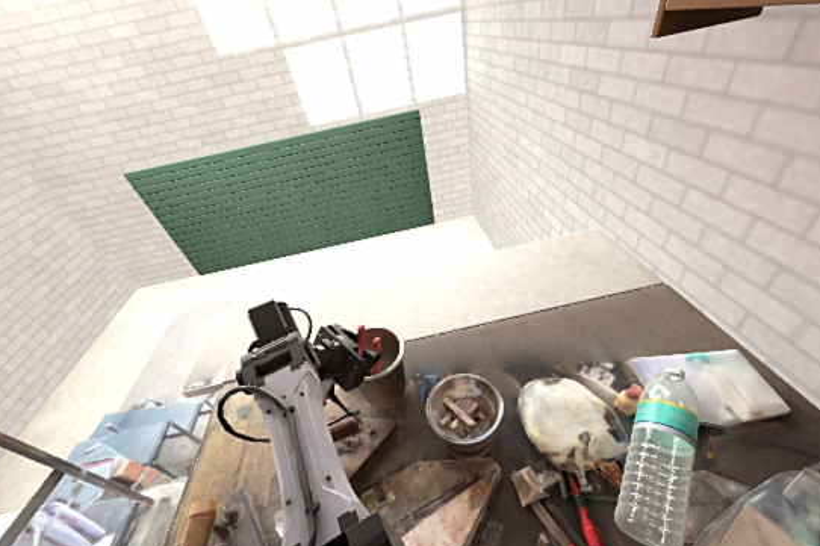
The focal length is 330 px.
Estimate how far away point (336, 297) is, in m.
1.049
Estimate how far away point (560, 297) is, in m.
0.892
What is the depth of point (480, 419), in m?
0.611
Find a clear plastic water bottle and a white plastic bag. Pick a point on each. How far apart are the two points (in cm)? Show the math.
Clear plastic water bottle: pixel (670, 443), depth ≈ 48.4 cm
White plastic bag: pixel (572, 425), depth ≈ 55.1 cm
Difference in the image plane ≈ 11.4 cm
Depth difference = 55.1 − 48.4 = 6.7 cm
Distance = √(difference in the image plane² + depth difference²) = √(11.4² + 6.7²) = 13.2 cm
